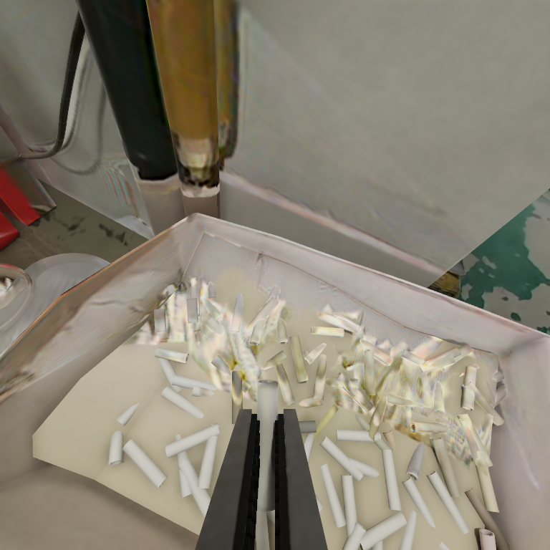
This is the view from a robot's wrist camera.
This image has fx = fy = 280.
Tell me the distance from the camera to the black cord at (69,72). -> around 218 mm
How far are the sleeve at (301,373) and the black cord at (69,72) from each other? -> around 291 mm
At what distance from the camera does the surface at (172,369) appear? -> around 193 mm
